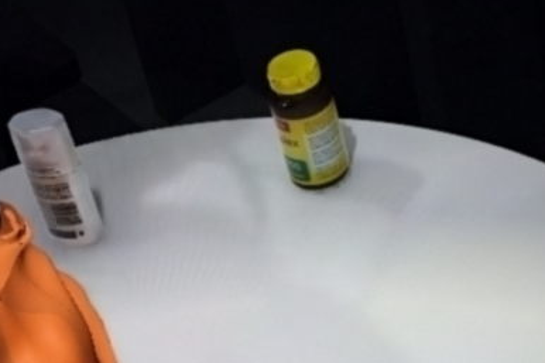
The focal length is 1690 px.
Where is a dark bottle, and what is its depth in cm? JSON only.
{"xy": [301, 141], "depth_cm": 131.1}
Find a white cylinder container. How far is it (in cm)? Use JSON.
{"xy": [60, 201], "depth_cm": 132.3}
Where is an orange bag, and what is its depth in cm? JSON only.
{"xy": [37, 325], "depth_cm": 116.9}
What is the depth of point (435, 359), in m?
1.161
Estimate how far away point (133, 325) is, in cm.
126.0
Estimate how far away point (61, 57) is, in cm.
163.9
